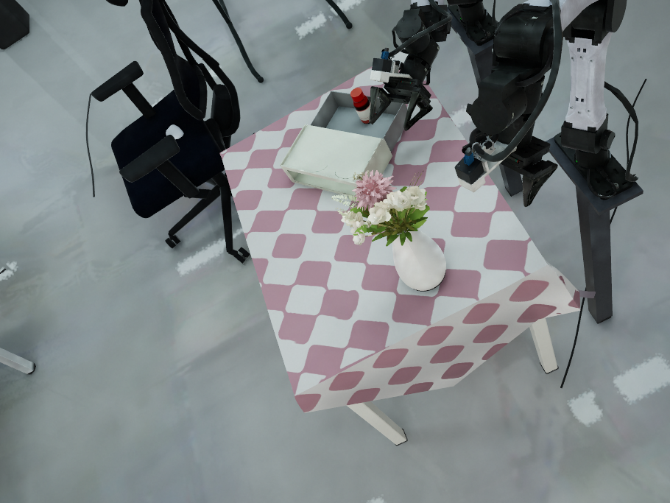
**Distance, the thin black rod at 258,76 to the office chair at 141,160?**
1.25m.

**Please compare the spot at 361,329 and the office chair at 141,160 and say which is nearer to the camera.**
The spot at 361,329.

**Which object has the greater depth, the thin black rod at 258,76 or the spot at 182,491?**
The thin black rod at 258,76.

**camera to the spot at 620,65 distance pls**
2.36m.

